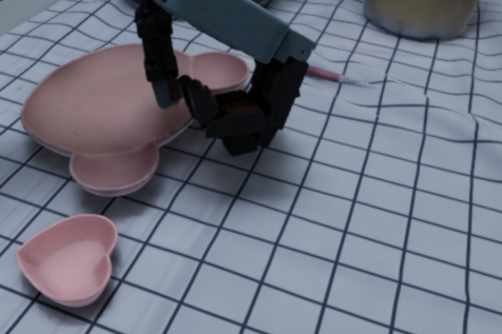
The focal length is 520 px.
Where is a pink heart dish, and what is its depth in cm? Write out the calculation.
Position in the image: (69, 249)
Opposite edges: (35, 287), (117, 232)
Span in the image = sqrt((117 - 35)^2 + (287 - 232)^2) = 99 px
Real span ≈ 6.7 cm
Distance from the camera = focal length * real span / span in the image = 520 * 6.7 / 99 = 35.2 cm
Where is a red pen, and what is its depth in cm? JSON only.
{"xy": [314, 71], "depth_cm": 57.4}
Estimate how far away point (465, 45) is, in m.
0.643
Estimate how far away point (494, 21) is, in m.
0.677
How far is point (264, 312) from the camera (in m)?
0.354
